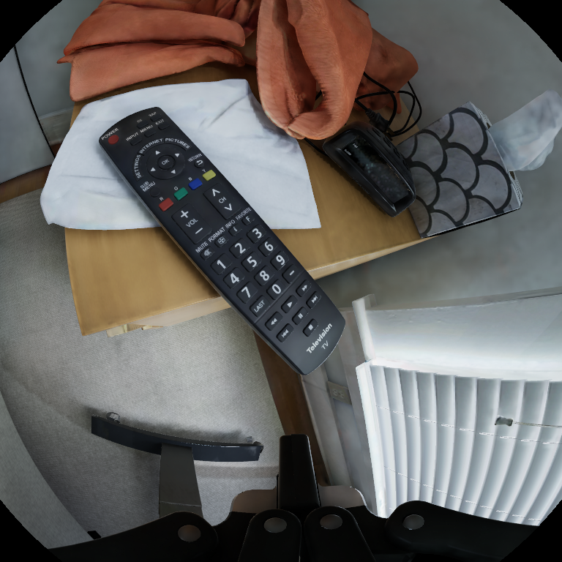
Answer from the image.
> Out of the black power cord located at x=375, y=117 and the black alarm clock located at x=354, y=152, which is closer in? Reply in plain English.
I'd say the black alarm clock.
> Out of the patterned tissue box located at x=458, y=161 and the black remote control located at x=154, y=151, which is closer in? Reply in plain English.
I'd say the black remote control.
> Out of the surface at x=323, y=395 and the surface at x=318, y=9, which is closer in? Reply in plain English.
I'd say the surface at x=318, y=9.
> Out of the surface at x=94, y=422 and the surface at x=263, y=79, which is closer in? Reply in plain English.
I'd say the surface at x=263, y=79.
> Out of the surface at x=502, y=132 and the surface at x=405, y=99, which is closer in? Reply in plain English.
I'd say the surface at x=502, y=132.
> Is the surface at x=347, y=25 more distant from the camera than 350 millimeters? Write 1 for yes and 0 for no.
0
